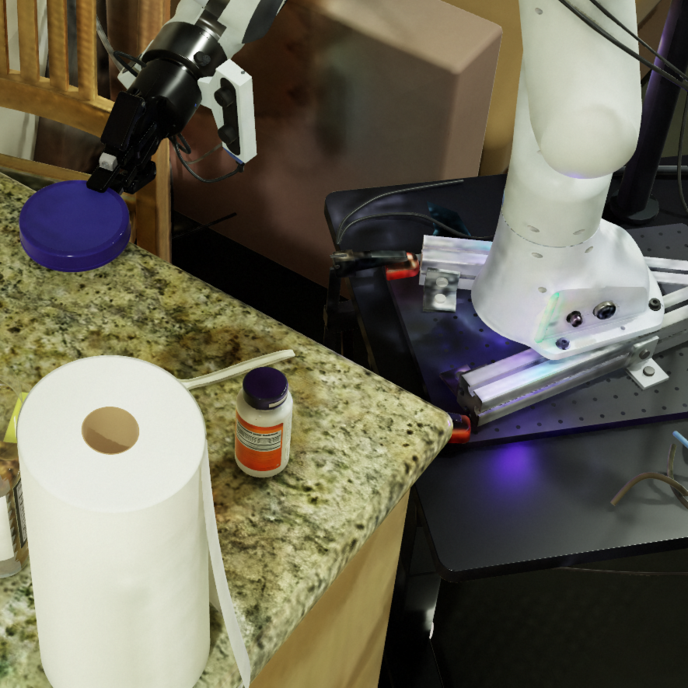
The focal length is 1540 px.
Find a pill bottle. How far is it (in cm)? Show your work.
Pixel: (270, 449)
Endpoints: (235, 432), (290, 434)
Size in the image = sqrt((290 - 235)^2 + (434 - 432)^2) = 55 px
Physical size: about 4.9 cm
Distance from the camera = focal length * physical size / size in the image = 1540 * 4.9 / 55 = 137.2 cm
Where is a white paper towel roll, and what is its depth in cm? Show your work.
Pixel: (92, 518)
Endpoints: (27, 537), (215, 517)
Size in the image = sqrt((215 - 27)^2 + (537 - 517)^2) = 189 px
Physical size: about 13.7 cm
Distance from the camera = focal length * physical size / size in the image = 1540 * 13.7 / 189 = 111.6 cm
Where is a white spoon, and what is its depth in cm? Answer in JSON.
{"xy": [235, 368], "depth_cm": 149.3}
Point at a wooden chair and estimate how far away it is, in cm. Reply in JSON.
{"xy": [33, 93], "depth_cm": 218.2}
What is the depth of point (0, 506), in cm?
124.0
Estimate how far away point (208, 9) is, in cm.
168.2
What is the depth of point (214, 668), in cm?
126.5
